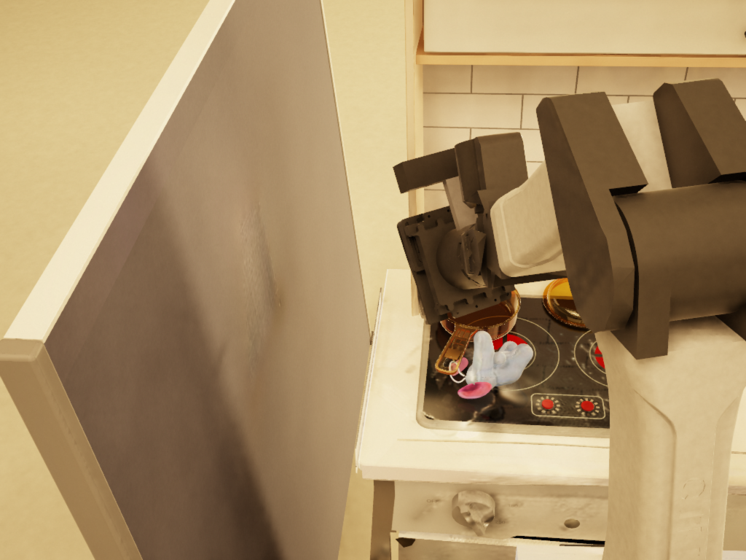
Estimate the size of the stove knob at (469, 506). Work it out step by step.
Physical size: about 4.1 cm
Endpoints: (454, 496), (492, 521)
Size in the image = sqrt((492 - 454)^2 + (521 - 496)^2) = 45 px
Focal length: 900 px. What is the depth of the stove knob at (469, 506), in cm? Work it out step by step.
Depth = focal length * physical size / size in the image = 900 * 4.1 / 45 = 82.0 cm
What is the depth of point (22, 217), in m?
2.338
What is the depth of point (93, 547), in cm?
67.1
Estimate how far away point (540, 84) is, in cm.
85.6
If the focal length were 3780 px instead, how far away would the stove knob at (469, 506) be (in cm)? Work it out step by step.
Depth = focal length * physical size / size in the image = 3780 * 4.1 / 45 = 344.4 cm
